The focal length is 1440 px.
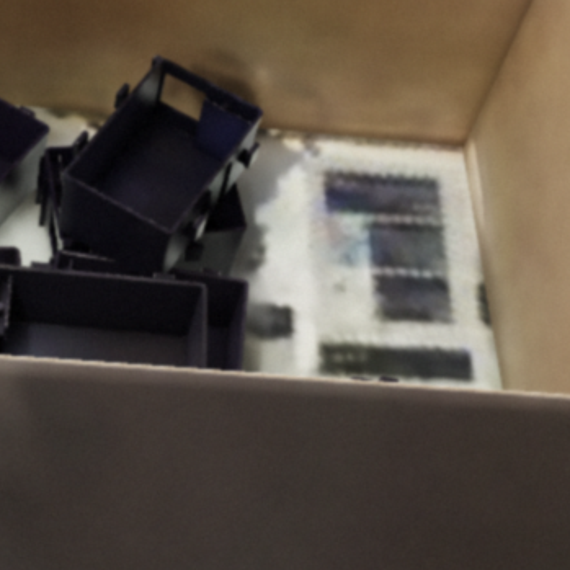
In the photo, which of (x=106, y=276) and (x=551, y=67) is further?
(x=551, y=67)

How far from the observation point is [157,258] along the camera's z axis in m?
0.885

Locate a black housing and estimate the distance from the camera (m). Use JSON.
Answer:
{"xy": [149, 151], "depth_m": 0.964}

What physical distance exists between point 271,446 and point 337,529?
60 millimetres

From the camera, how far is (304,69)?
1029 mm

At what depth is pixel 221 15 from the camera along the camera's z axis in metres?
0.979

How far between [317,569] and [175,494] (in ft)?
0.265

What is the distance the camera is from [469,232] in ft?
3.469

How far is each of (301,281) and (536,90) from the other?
20.7 centimetres

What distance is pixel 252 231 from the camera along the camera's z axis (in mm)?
1017

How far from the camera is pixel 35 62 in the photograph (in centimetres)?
100.6

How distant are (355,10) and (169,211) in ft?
0.633

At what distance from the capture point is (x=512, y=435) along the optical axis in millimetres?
604

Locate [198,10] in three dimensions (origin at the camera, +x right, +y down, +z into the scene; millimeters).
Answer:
(-59, -187, 974)

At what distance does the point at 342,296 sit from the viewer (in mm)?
1001

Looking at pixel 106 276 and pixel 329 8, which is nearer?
pixel 106 276

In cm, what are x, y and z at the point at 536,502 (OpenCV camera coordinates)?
(10.9, 9.4, 63.0)
